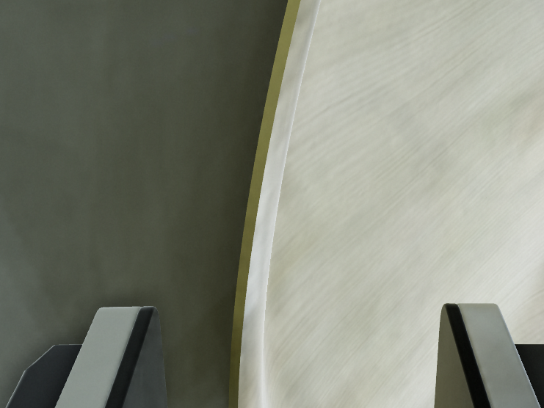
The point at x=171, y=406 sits 13 cm from the camera.
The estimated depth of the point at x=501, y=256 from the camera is 24 cm.
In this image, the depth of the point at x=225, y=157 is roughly 12 cm.
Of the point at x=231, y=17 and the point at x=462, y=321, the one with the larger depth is the point at x=231, y=17.
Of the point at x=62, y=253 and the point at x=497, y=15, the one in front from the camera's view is the point at x=62, y=253.
